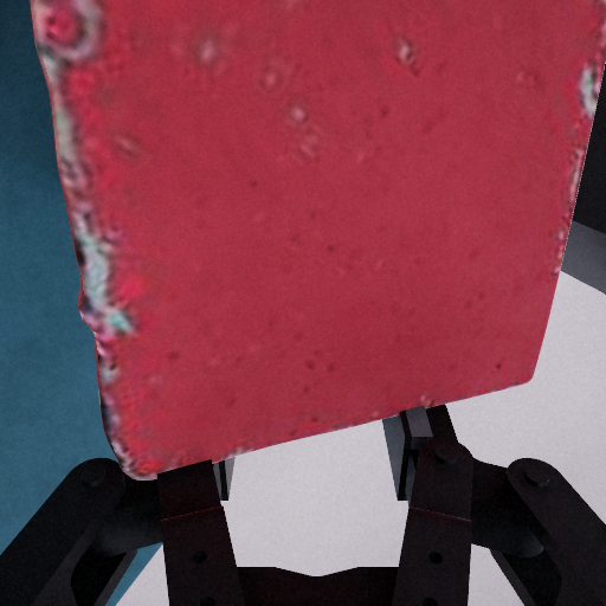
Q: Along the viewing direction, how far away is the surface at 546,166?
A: 12.8 cm
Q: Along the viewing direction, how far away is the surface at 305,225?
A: 11.3 cm
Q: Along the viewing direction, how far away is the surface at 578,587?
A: 10.8 cm
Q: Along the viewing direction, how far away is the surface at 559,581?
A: 12.7 cm
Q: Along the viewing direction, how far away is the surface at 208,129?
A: 9.9 cm
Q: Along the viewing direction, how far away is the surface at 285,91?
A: 10.1 cm
